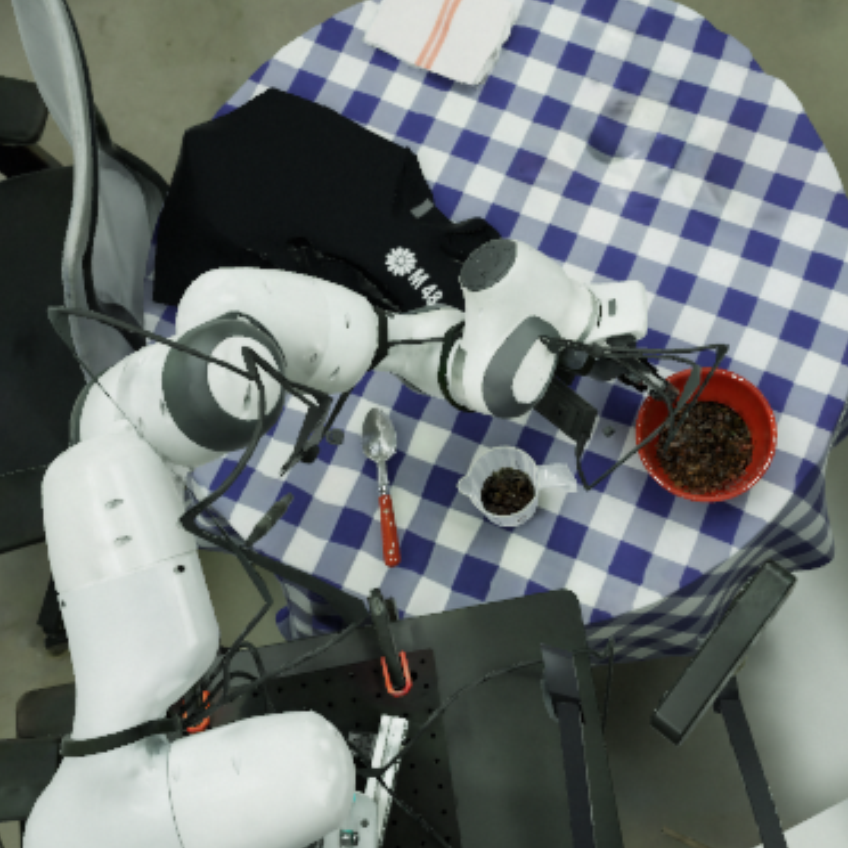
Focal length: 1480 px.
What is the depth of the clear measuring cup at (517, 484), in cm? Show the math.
Real size ≈ 9.1 cm
Edges: (495, 447), (534, 512)
Apparent size = √((534 − 495)² + (512 − 447)²) = 76 px
Distance from the camera = focal length × real size / apparent size = 1480 × 9.1 / 76 = 177.2 cm
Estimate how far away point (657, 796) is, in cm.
234.1
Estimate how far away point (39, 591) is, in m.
2.496
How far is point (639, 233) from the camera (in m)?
1.902
